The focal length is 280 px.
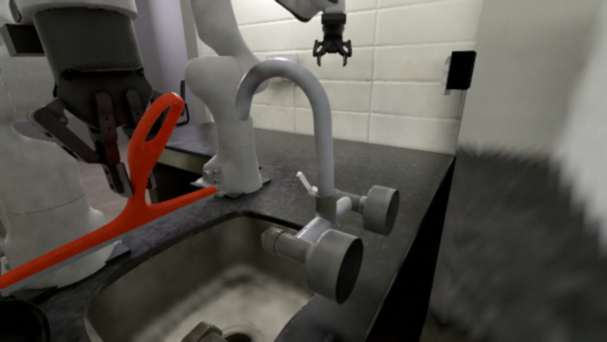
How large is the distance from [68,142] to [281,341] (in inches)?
13.75

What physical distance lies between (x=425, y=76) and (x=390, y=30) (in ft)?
0.836

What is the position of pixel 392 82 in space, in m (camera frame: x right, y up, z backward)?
(0.409, 0.409, -1.289)

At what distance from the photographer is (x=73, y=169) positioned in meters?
0.490

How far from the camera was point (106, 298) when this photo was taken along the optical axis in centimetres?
54.2

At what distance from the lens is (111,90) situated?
0.273 m

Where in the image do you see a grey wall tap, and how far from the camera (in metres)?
(324, 244), 0.288 metres

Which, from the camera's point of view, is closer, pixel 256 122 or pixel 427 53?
pixel 427 53

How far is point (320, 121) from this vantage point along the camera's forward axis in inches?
13.22

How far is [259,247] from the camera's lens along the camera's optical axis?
30.83 inches

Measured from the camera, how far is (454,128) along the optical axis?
1.199 m

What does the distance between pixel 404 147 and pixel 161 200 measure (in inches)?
57.23

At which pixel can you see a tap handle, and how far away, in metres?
[301, 179], 0.451 metres

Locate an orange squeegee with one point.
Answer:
(148, 155)

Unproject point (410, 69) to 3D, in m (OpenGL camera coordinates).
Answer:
(0.469, 0.444, -1.230)

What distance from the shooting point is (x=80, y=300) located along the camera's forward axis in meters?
0.466

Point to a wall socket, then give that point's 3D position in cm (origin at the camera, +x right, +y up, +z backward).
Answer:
(446, 75), at (33.2, 22.2, -65.0)

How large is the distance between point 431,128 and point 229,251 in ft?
3.263

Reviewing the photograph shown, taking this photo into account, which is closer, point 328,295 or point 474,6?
point 328,295

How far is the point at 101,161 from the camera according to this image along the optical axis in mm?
275

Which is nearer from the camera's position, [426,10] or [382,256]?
[382,256]
